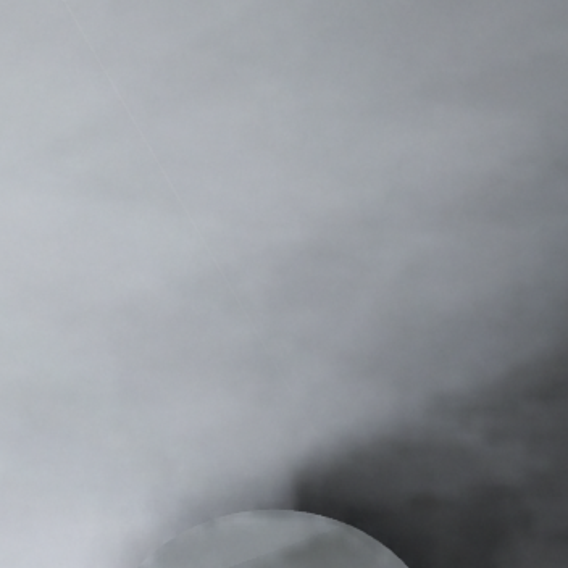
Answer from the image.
From the viewpoint of this photo, point 242,176 is 2 inches away.
Relative to the camera, point 96,175 sits at a depth of 2 inches.
